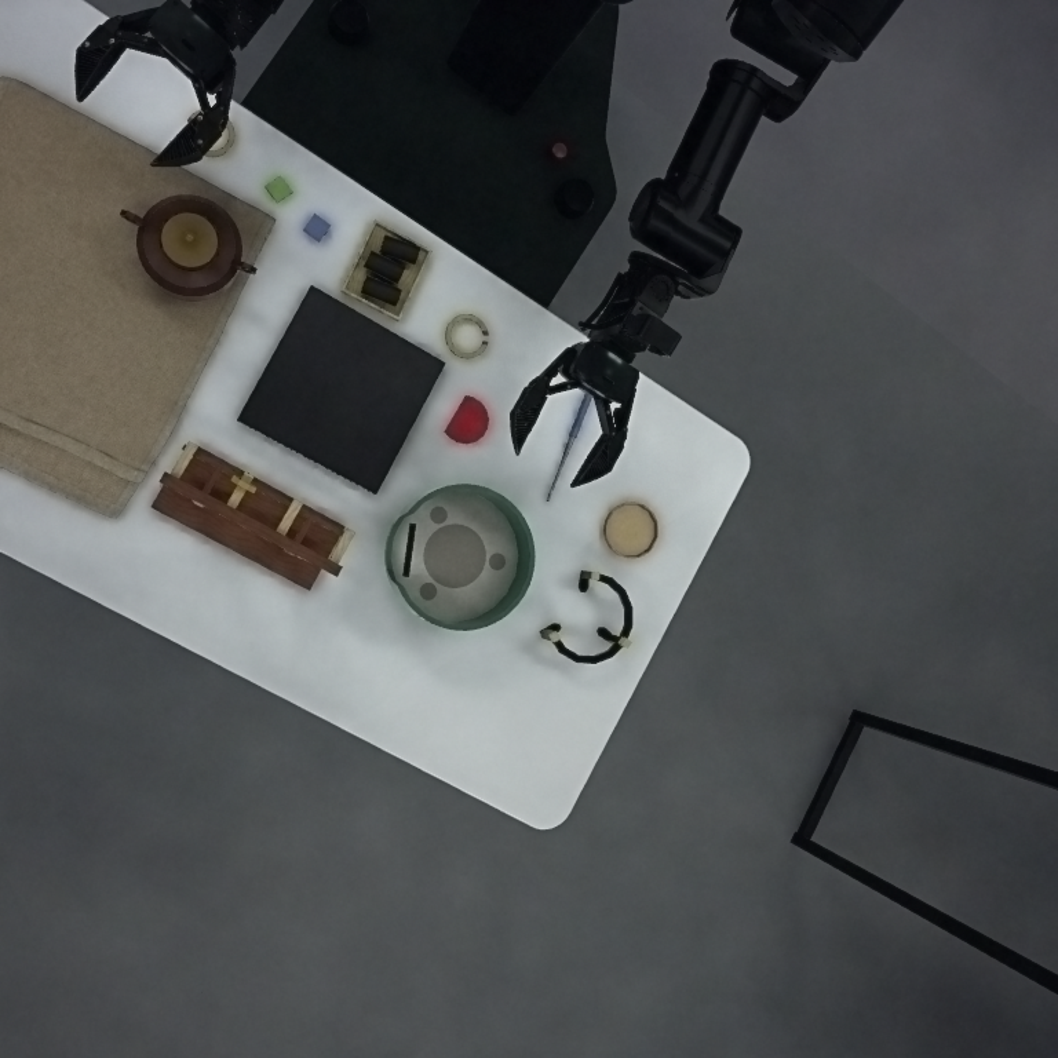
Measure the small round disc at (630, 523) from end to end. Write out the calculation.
Real size ≈ 7.6 cm
Endpoints: (630, 501), (630, 557)
Apparent size = 557 - 501 = 56 px
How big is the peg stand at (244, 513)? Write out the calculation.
Real size ≈ 19.4 cm
Endpoints: (165, 471), (338, 563)
Apparent size = sqrt((338 - 165)^2 + (563 - 471)^2) = 196 px
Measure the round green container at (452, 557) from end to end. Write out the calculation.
Real size ≈ 18.3 cm
Endpoints: (392, 522), (527, 589)
Apparent size = sqrt((527 - 392)^2 + (589 - 522)^2) = 151 px
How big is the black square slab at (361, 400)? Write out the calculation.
Real size ≈ 18.9 cm
Endpoints: (273, 352), (411, 427)
Apparent size = sqrt((411 - 273)^2 + (427 - 352)^2) = 157 px
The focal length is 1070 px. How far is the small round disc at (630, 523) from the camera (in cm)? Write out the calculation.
Distance = focal length * real size / apparent size = 1070 * 7.6 / 56 = 145.2 cm
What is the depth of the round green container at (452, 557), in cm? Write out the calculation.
Distance = focal length * real size / apparent size = 1070 * 18.3 / 151 = 129.7 cm
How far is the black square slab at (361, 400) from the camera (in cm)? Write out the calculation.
Distance = focal length * real size / apparent size = 1070 * 18.9 / 157 = 128.8 cm
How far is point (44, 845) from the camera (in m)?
1.965
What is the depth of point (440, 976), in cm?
218.6
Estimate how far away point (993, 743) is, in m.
2.573
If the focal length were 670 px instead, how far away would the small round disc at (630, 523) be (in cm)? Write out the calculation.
Distance = focal length * real size / apparent size = 670 * 7.6 / 56 = 90.9 cm
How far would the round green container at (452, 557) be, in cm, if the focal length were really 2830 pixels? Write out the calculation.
Distance = focal length * real size / apparent size = 2830 * 18.3 / 151 = 343.0 cm
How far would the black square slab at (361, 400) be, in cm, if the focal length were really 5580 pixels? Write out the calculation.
Distance = focal length * real size / apparent size = 5580 * 18.9 / 157 = 671.7 cm
